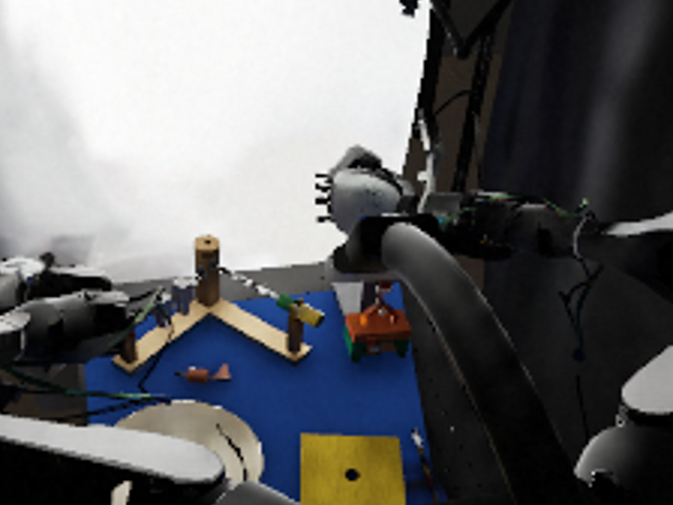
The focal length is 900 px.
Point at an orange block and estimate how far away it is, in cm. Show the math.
Pixel: (368, 341)
Opposite edges: (343, 334), (411, 327)
Size in the image = √((411 − 343)² + (334 − 327)²) = 68 px
True size ≈ 9.4 cm
Depth = focal length × true size ÷ size in the image = 900 × 9.4 ÷ 68 = 124.4 cm
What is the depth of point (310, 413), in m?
1.169
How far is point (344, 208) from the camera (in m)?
1.133
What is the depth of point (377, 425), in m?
1.161
